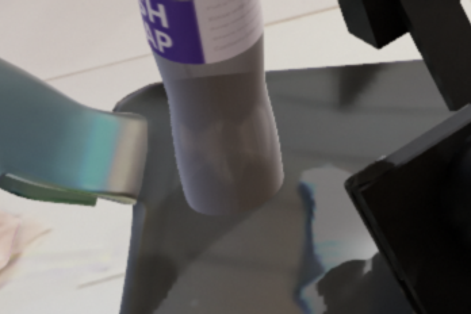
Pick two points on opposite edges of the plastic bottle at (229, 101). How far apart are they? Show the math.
Real span ≈ 5.0 cm
Edges: (169, 109), (267, 97)
Span in pixels = √((267 − 169)² + (109 − 97)²) = 99 px
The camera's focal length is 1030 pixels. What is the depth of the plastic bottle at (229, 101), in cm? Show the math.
Depth = focal length × real span / span in pixels = 1030 × 5.0 / 99 = 52.0 cm
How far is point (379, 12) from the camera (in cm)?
36.0
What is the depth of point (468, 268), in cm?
38.7
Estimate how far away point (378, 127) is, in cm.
60.4
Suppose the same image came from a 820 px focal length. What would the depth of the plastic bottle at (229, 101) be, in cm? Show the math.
Depth = focal length × real span / span in pixels = 820 × 5.0 / 99 = 41.4 cm
